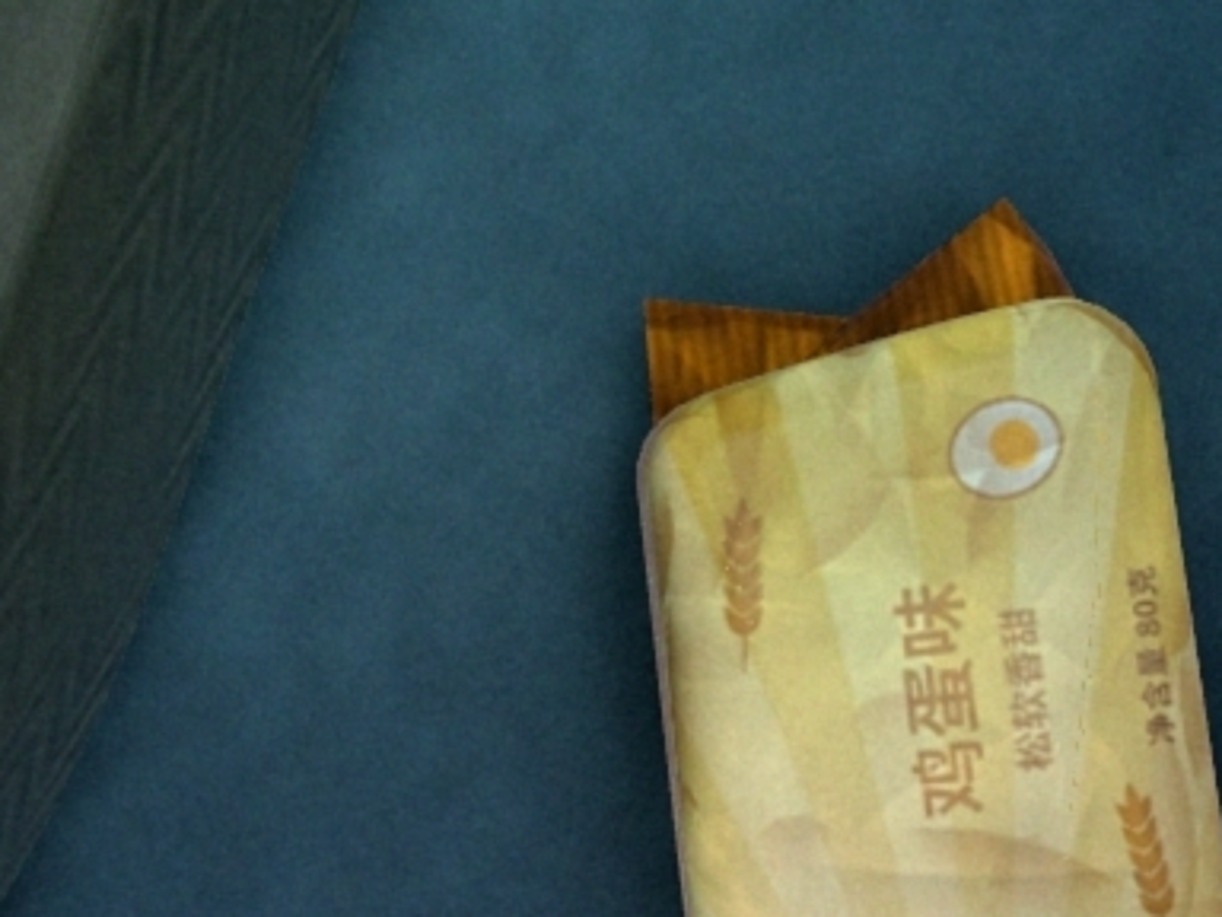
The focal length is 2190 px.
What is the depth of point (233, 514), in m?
0.264
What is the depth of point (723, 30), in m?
0.275
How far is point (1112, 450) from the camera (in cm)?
23.9
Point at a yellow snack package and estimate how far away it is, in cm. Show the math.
Pixel: (892, 485)
Edges: (656, 643), (1186, 585)
Apparent size = sqrt((1186 - 656)^2 + (643 - 585)^2) = 533 px
Actual size: about 5.8 cm
Distance from the camera = focal length * actual size / apparent size = 2190 * 5.8 / 533 = 23.8 cm
